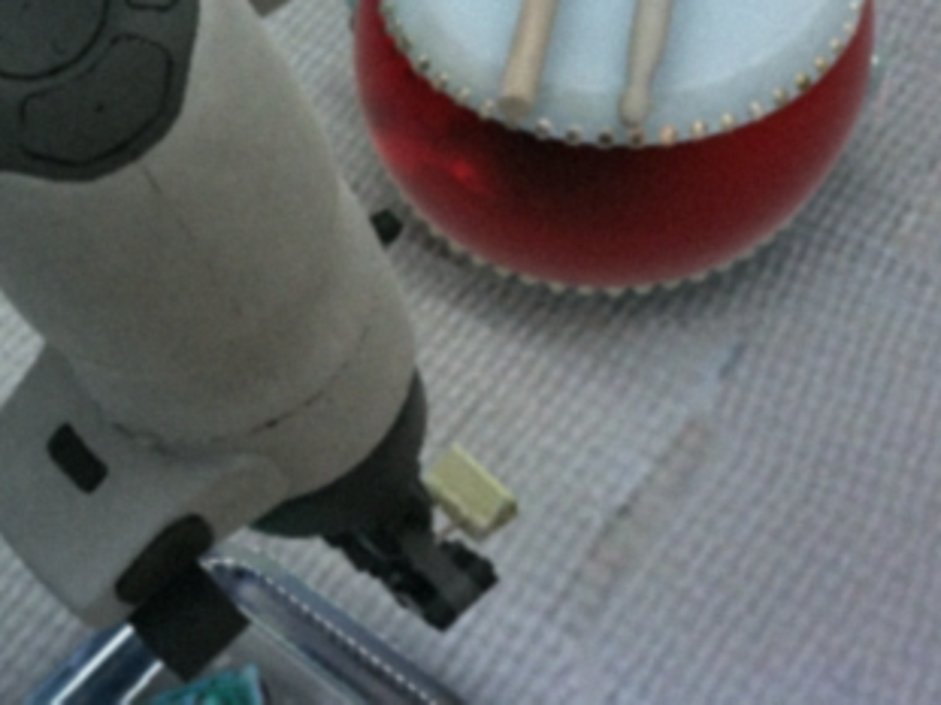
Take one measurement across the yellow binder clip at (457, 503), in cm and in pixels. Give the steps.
Physical size ≈ 3.2 cm
Endpoints: (429, 475), (489, 535)
Size in the image = √((489 - 429)² + (535 - 475)²) = 85 px
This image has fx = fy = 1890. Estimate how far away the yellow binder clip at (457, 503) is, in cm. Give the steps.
Depth = focal length × physical size / size in the image = 1890 × 3.2 / 85 = 71.2 cm
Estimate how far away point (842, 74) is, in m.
0.81
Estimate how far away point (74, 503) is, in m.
0.51
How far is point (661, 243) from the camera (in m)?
0.81
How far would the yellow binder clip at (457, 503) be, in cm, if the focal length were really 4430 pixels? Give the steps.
Depth = focal length × physical size / size in the image = 4430 × 3.2 / 85 = 166.8 cm
